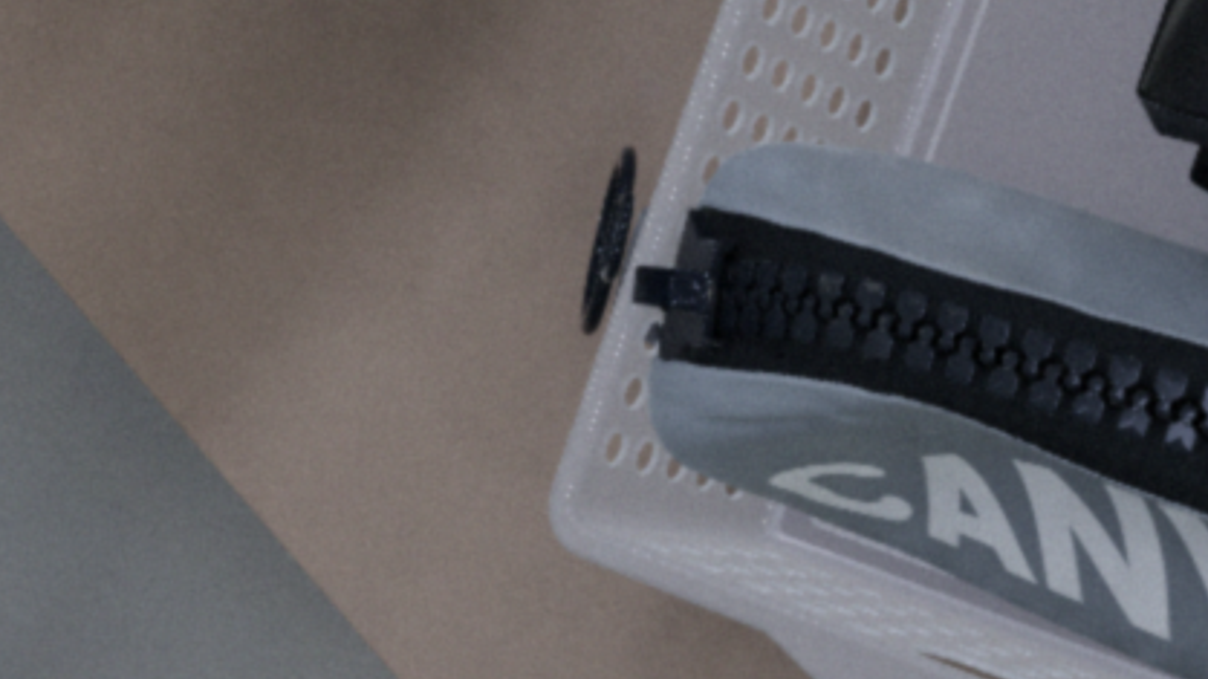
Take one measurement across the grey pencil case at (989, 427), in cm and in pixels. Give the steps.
Actual size ≈ 8.1 cm
Opposite edges: (936, 568), (1074, 206)
Size in pixels = √((1074 − 936)² + (568 − 206)²) = 387 px
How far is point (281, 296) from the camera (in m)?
0.822
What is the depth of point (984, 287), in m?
0.615
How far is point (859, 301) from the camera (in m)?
0.625
